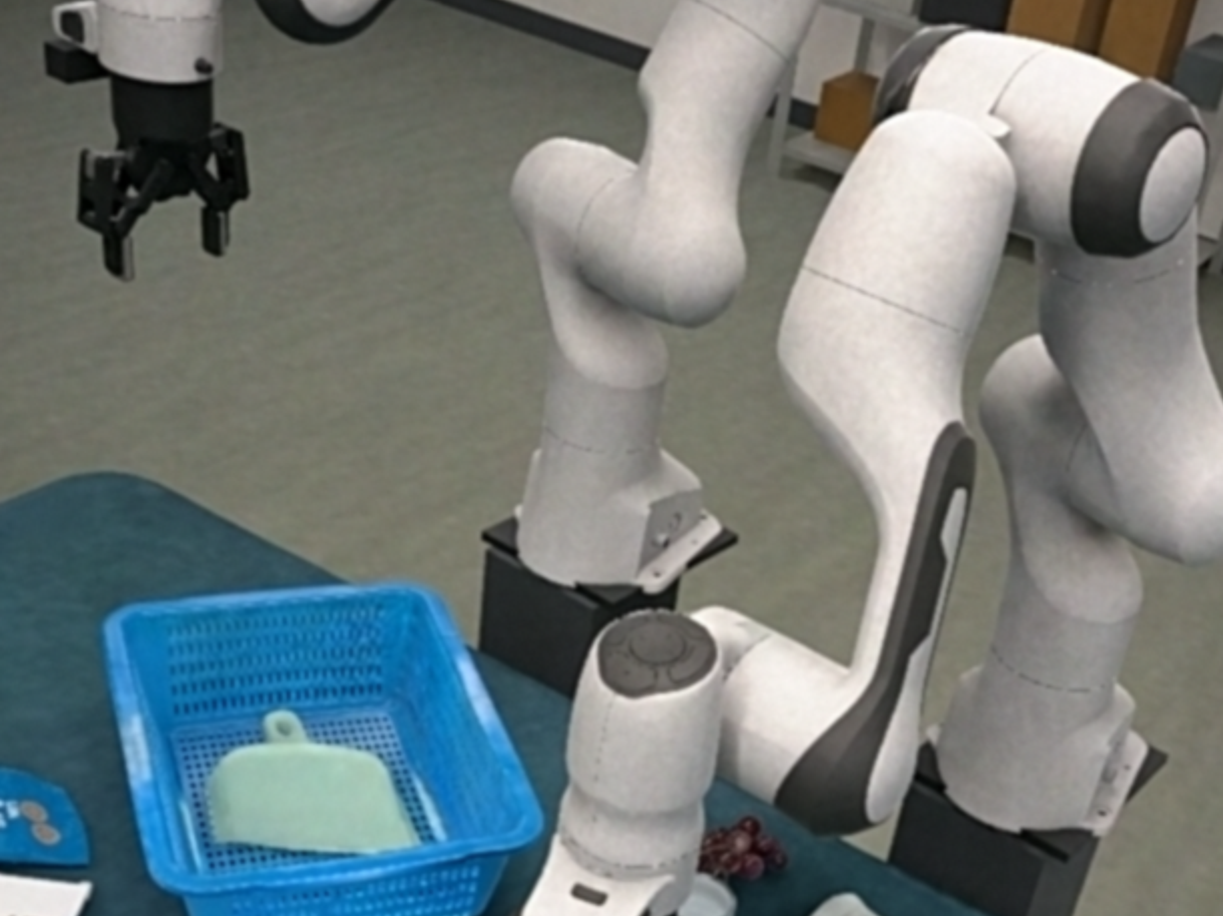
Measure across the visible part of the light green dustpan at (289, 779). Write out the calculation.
Actual size ≈ 14.1 cm
Edge pixels: (208, 774), (394, 787)
Size in pixels = sqrt((394 - 208)^2 + (787 - 774)^2) = 186 px
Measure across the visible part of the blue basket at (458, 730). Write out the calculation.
Actual size ≈ 26.5 cm
Edge pixels: (132, 791), (502, 726)
Size in pixels = sqrt((502 - 132)^2 + (791 - 726)^2) = 376 px
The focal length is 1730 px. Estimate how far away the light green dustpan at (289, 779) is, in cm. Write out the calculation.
Distance = focal length * actual size / size in pixels = 1730 * 14.1 / 186 = 131.1 cm
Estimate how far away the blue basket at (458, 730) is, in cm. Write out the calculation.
Distance = focal length * actual size / size in pixels = 1730 * 26.5 / 376 = 121.9 cm
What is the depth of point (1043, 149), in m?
1.012
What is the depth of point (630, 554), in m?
1.665
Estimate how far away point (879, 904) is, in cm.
137.2
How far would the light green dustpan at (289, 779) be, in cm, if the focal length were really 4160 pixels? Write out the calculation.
Distance = focal length * actual size / size in pixels = 4160 * 14.1 / 186 = 315.4 cm
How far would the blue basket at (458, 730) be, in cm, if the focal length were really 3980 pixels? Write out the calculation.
Distance = focal length * actual size / size in pixels = 3980 * 26.5 / 376 = 280.5 cm
